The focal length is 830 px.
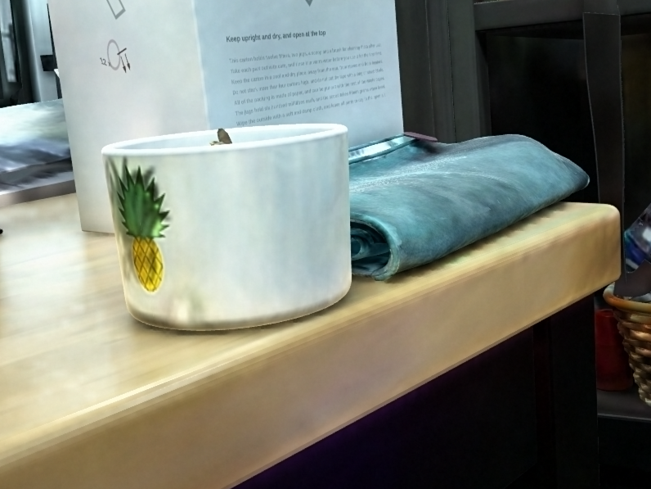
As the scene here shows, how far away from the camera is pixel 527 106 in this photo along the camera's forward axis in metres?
0.96

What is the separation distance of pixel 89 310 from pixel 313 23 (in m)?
0.21

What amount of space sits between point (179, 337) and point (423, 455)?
12.6 centimetres

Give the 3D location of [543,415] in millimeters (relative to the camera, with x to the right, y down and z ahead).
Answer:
(104, 82, 397)

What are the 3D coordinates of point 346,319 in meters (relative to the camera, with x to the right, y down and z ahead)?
(0.007, 0.024, 0.264)

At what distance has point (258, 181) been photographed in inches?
9.52

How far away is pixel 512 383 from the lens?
1.236 ft

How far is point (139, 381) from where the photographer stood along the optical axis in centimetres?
21.7

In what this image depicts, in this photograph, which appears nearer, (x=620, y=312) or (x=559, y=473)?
(x=559, y=473)

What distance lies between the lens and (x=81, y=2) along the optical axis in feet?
1.37

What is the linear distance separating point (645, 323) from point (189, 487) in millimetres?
593

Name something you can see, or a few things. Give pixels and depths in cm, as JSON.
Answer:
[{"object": "teal cloth", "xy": [406, 196], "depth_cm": 33.0}, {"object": "small white bowl", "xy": [199, 249], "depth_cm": 24.5}]

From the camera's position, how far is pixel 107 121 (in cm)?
42.4

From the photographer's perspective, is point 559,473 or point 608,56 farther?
point 608,56

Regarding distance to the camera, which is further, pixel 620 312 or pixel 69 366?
pixel 620 312

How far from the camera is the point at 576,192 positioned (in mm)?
1140

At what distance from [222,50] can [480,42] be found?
45.8cm

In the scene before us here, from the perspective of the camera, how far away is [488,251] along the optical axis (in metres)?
0.33
